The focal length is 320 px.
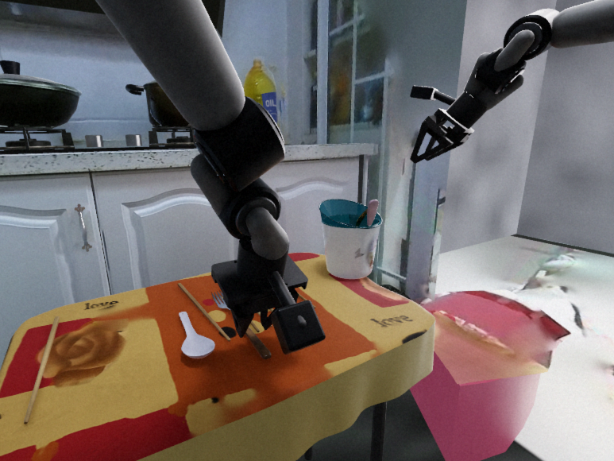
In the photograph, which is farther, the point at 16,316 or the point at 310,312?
the point at 16,316

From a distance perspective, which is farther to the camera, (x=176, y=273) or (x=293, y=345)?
(x=176, y=273)

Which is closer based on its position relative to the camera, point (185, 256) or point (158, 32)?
point (158, 32)

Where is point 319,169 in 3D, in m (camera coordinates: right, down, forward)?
(0.035, -0.204, 1.101)

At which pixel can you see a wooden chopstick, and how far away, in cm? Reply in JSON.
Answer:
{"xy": [32, 400], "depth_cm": 31.9}

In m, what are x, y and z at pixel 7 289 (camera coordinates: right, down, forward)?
(-0.710, 0.141, 0.692)

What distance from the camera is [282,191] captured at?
1.042 meters

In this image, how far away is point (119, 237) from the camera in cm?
80.4

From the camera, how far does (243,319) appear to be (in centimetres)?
35.8

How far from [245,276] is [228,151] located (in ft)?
0.513

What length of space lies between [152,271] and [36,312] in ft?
0.934

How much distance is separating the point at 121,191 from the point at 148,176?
0.079 m

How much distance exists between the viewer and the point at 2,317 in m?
0.697

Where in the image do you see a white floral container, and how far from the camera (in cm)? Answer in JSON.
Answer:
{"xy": [343, 216], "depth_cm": 72.6}

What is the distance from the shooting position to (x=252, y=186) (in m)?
0.286

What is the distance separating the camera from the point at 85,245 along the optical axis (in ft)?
2.494

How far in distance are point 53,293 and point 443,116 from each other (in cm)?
97.0

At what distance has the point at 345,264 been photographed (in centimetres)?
64.5

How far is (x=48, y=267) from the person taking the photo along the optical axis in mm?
728

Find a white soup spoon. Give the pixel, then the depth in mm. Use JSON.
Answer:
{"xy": [193, 347], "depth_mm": 421}
